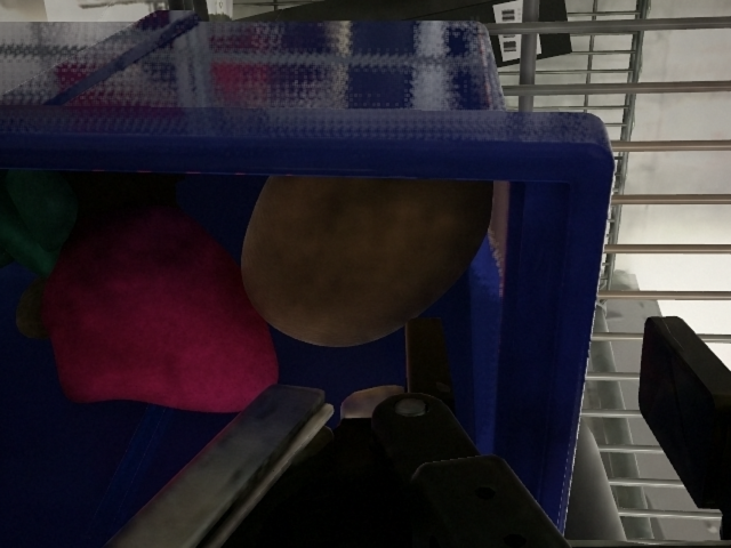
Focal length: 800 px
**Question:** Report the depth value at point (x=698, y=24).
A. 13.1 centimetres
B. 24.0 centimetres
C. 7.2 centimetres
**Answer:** B. 24.0 centimetres

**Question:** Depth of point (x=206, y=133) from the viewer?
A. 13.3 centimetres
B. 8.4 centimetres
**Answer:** A. 13.3 centimetres

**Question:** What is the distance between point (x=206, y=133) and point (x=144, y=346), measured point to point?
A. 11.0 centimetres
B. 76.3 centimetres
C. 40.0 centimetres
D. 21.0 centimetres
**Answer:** A. 11.0 centimetres

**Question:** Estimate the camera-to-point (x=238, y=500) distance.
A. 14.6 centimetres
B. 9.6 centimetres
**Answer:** B. 9.6 centimetres

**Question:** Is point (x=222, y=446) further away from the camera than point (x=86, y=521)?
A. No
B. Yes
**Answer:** A. No

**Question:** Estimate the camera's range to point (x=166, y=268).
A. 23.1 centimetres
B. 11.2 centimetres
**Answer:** A. 23.1 centimetres

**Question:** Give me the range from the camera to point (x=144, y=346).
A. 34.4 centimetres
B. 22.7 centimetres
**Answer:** B. 22.7 centimetres

